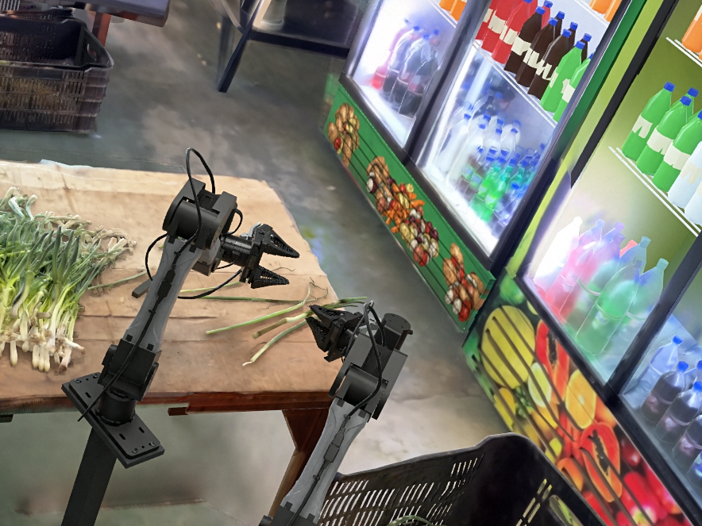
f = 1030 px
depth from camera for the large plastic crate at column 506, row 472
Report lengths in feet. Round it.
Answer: 7
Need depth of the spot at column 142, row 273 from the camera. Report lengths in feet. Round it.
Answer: 7
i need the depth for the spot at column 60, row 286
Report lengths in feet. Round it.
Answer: 7
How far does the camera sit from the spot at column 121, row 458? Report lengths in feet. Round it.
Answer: 6
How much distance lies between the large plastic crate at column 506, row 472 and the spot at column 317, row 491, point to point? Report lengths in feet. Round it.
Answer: 2
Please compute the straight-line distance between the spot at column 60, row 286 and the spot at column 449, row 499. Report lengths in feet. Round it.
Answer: 3
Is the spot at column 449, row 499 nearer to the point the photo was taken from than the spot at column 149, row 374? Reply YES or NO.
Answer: NO
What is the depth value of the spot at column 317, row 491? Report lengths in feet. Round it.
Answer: 5
